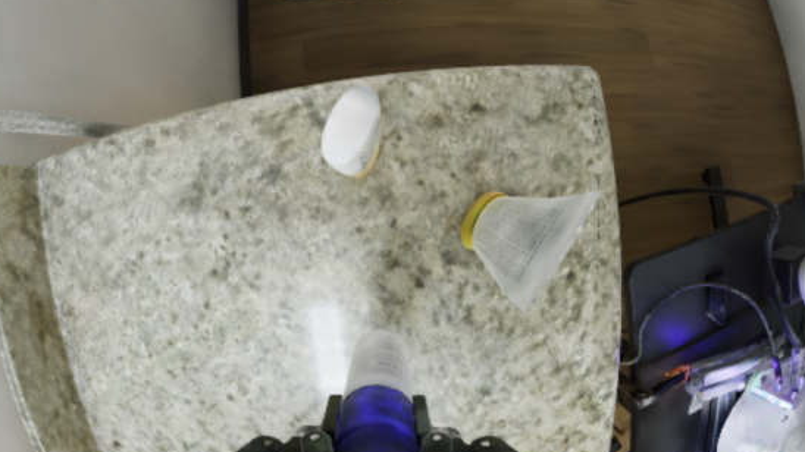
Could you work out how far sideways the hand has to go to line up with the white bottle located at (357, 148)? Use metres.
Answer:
0.009 meters left.
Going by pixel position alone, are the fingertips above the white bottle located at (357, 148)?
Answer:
No.
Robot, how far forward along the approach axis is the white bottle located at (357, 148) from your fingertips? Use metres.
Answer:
Approx. 0.005 meters.
